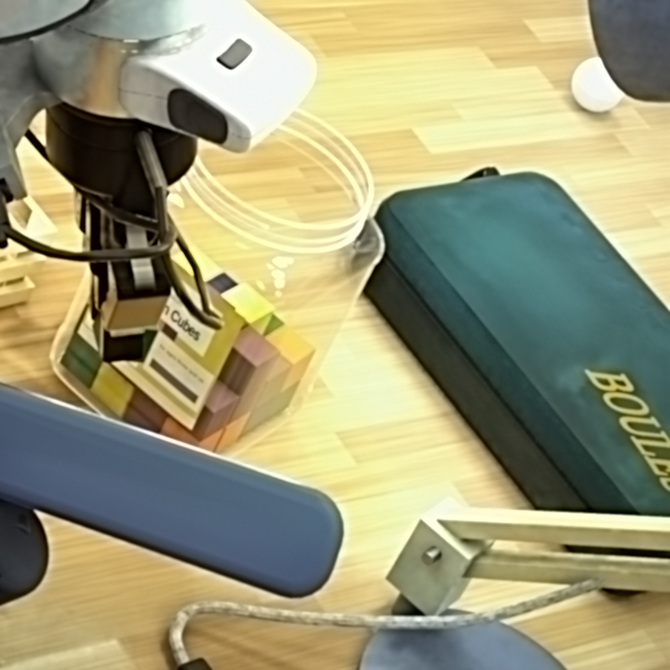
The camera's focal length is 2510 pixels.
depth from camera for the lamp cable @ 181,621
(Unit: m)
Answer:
Roughly 1.35 meters from the viewpoint.
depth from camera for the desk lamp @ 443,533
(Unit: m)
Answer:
Roughly 1.38 meters from the viewpoint.
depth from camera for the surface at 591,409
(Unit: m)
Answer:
Roughly 1.53 meters from the viewpoint.
